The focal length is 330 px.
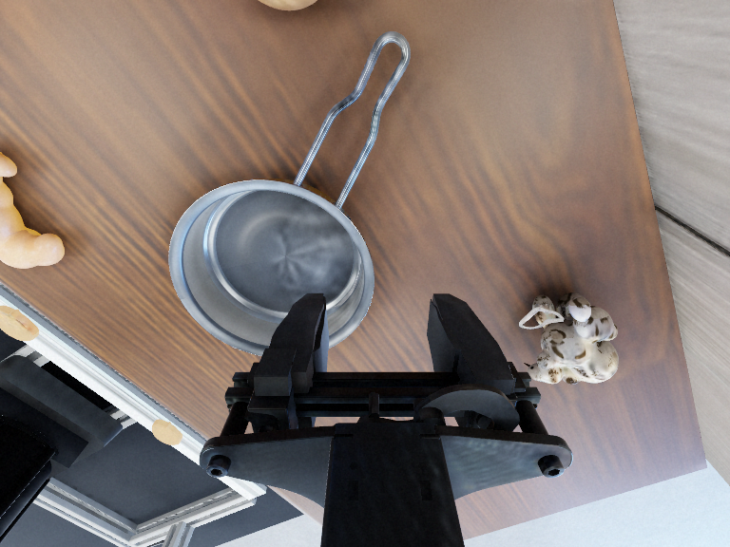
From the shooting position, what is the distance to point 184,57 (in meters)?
0.147

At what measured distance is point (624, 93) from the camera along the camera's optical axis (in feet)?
0.511

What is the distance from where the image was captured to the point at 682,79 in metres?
0.128

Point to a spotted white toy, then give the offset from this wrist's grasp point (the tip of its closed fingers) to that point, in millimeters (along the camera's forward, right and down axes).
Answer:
(579, 357), offset (36, 111, 27)

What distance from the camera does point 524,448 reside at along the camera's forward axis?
8.8cm

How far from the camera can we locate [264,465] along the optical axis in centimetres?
9.2

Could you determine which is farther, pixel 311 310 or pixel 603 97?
pixel 603 97

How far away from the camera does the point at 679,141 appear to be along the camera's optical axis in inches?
5.70

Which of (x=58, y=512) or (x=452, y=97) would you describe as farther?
(x=58, y=512)

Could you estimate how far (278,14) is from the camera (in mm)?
140

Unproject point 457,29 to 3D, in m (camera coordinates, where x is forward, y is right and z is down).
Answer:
(0.144, 0.040, -0.105)

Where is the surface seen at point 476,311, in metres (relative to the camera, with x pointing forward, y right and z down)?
(0.212, 0.071, 0.024)

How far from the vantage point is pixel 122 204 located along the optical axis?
178 mm

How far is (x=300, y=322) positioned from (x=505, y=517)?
343 mm

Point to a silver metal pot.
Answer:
(235, 298)

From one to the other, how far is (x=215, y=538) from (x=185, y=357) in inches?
15.26

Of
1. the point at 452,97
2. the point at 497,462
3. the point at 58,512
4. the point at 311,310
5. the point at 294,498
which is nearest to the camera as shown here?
the point at 497,462

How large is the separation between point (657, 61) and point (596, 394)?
0.217m

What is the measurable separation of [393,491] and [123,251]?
195 millimetres
